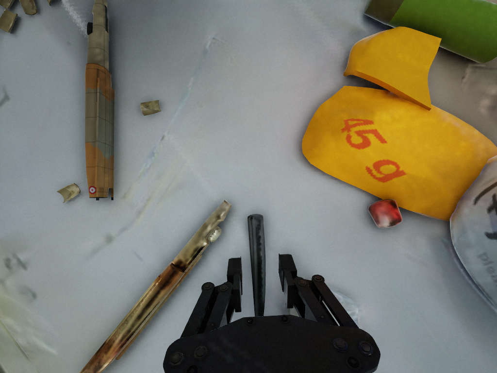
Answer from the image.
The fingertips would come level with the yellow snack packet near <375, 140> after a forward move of 35 millimetres.
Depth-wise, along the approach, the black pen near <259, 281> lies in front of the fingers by 12 millimetres.
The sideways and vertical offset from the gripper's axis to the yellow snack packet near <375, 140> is 86 millimetres to the right and 80 millimetres up.
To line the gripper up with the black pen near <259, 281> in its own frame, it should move 1 millimetre to the right and 29 millimetres down.
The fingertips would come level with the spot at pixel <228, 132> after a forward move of 68 millimetres.
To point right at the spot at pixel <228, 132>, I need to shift 23 millimetres to the left and 81 millimetres up.
